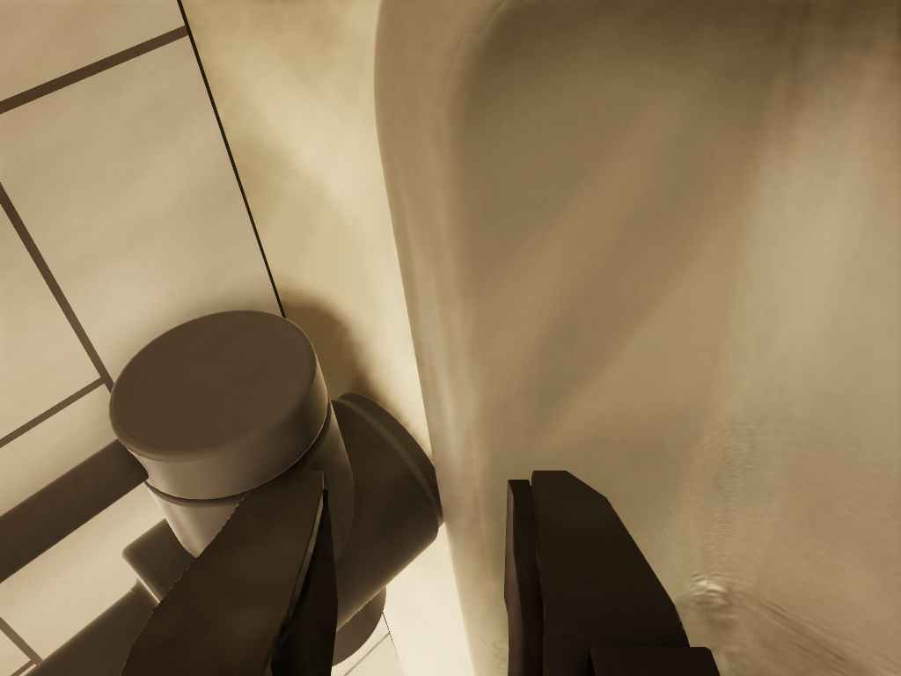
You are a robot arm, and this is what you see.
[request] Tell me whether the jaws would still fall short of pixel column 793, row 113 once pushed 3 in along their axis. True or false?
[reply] False
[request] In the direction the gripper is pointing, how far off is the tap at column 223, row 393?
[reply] ~0.4 in
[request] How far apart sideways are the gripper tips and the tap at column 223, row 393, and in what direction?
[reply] 1.2 in left
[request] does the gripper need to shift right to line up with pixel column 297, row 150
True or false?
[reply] False
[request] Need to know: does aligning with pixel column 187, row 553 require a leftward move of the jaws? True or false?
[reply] True
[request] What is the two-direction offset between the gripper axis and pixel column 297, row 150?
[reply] 0.8 in left, 2.0 in up
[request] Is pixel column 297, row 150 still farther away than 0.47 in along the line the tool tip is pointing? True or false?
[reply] True
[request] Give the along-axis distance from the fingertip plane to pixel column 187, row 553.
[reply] ~0.4 in
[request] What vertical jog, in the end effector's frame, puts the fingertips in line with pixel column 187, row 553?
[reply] 0.5 in down
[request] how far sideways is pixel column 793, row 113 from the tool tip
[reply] 2.3 in right
